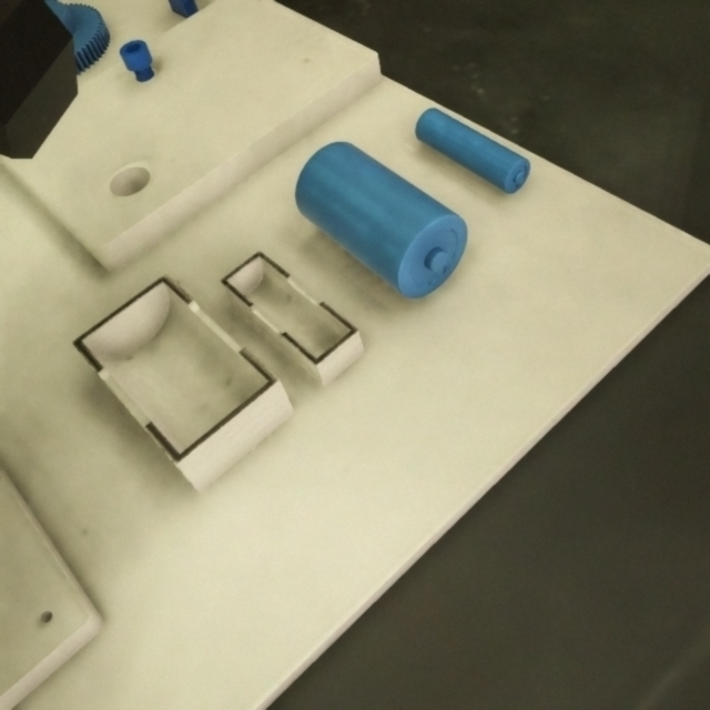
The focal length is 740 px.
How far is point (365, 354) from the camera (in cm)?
25.0
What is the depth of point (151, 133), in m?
0.318
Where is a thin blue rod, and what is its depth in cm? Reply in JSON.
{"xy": [505, 176], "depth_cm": 27.2}
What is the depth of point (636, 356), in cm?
23.9
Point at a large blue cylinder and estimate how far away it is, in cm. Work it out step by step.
Location: (338, 195)
Edges: (302, 168), (453, 270)
Size in pixels = √((453 − 302)² + (270 − 168)²) = 182 px
Actual size ≈ 6.5 cm
Depth = focal length × actual size / size in pixels = 740 × 6.5 / 182 = 26.4 cm
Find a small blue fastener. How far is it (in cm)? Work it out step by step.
Location: (133, 50)
Edges: (126, 67), (150, 55)
Size in pixels = √((150 − 126)² + (67 − 55)²) = 27 px
Actual size ≈ 1.2 cm
Depth = focal length × actual size / size in pixels = 740 × 1.2 / 27 = 32.9 cm
